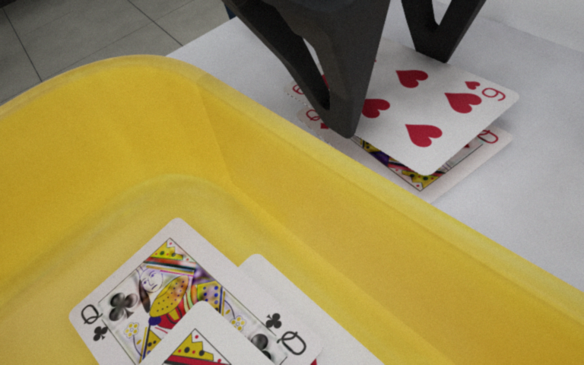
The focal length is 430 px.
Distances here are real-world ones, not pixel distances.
spatial distance the spot at (82, 204) to the spot at (396, 213)	14.4 cm
the spot at (150, 66) or the spot at (396, 213) farther away	The spot at (150, 66)
the spot at (40, 152) camera depth	16.4 cm
the spot at (82, 204) distance from lens	18.3 cm
camera distance the spot at (423, 20) minus the spot at (515, 280)	10.3 cm
estimated depth of the spot at (42, 151)	16.5 cm
d(the spot at (42, 151), the spot at (423, 20))	16.0 cm
